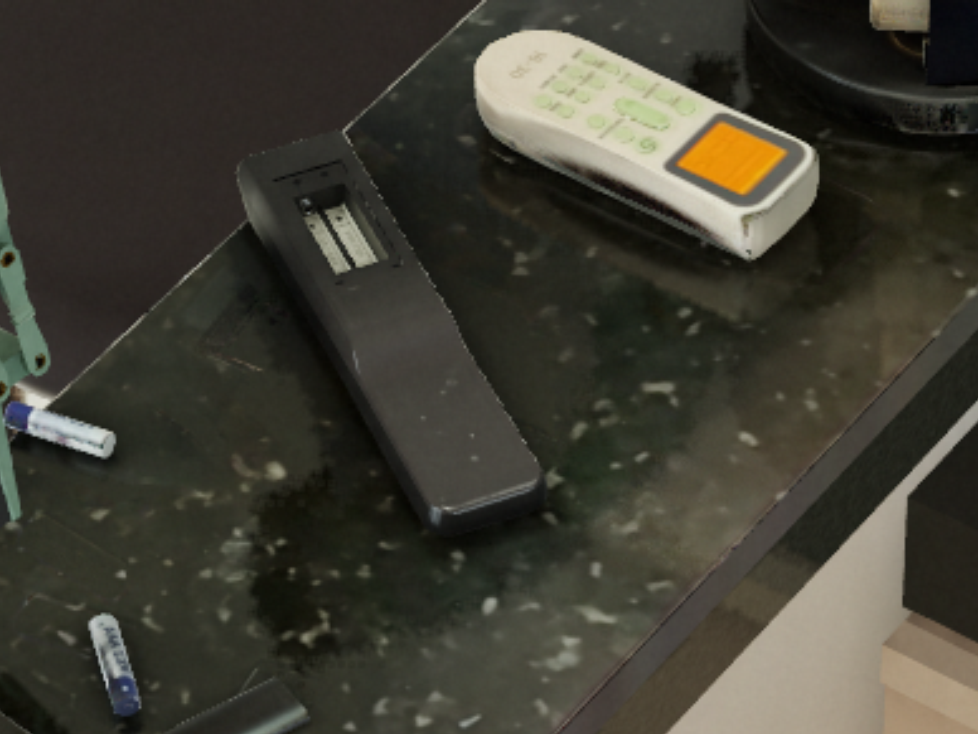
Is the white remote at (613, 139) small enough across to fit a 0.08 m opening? Yes.
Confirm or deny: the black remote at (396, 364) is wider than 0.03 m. Yes.
